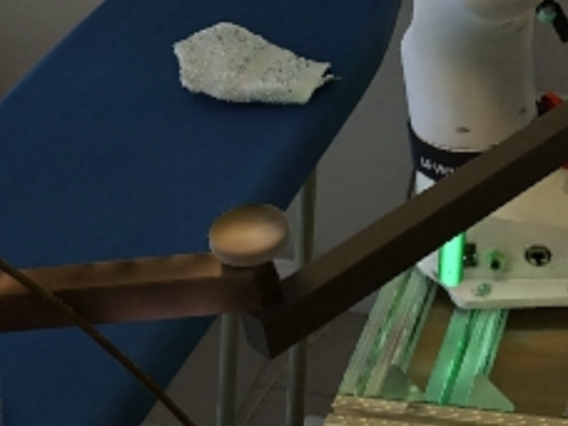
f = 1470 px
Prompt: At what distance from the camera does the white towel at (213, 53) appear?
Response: 1.50 meters

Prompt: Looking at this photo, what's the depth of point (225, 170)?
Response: 1.42 meters

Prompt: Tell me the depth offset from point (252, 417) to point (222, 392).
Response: -0.57 meters

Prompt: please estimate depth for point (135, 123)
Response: 1.50 meters

